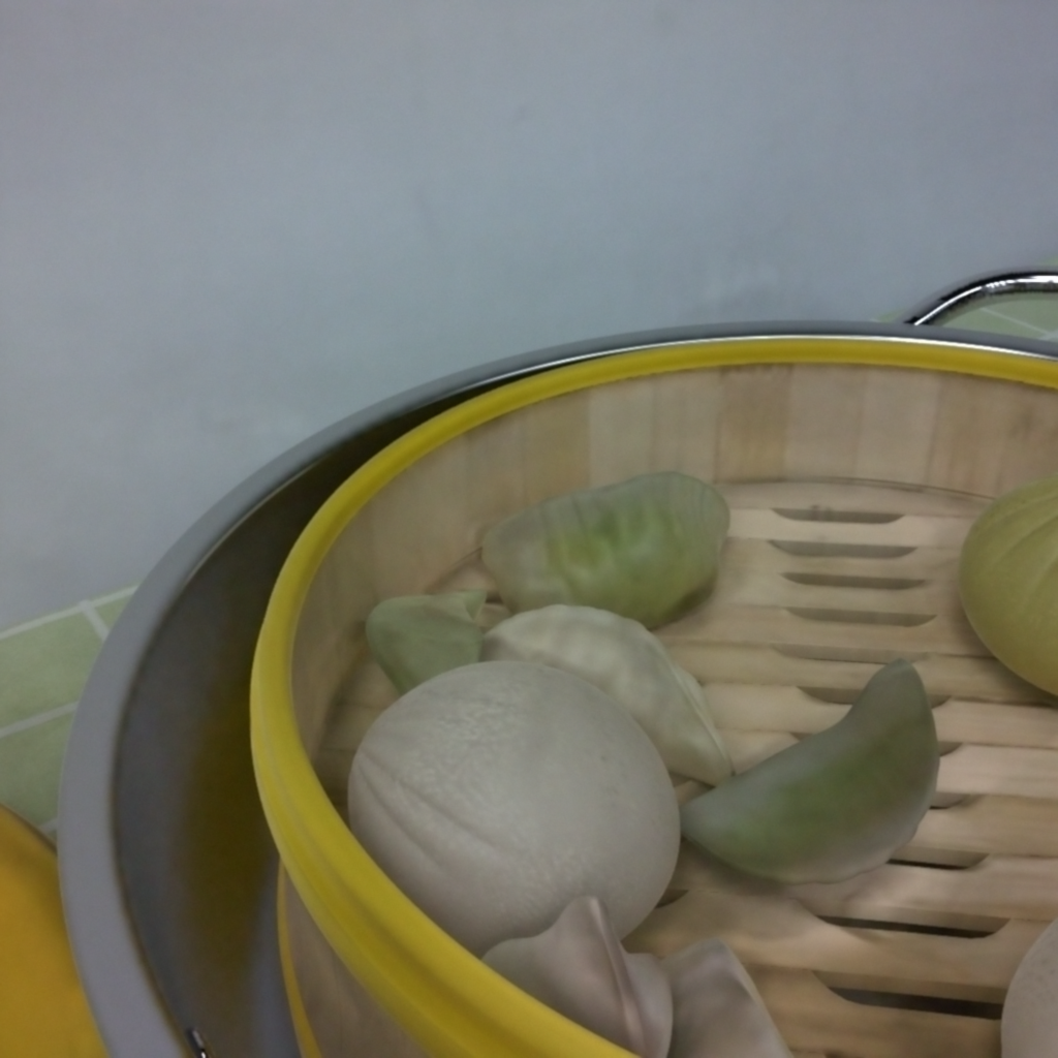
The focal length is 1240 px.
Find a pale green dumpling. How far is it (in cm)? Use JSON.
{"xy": [621, 538], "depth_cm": 25.6}
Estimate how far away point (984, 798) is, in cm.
21.9
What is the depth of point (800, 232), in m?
0.485
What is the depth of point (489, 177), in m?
0.390
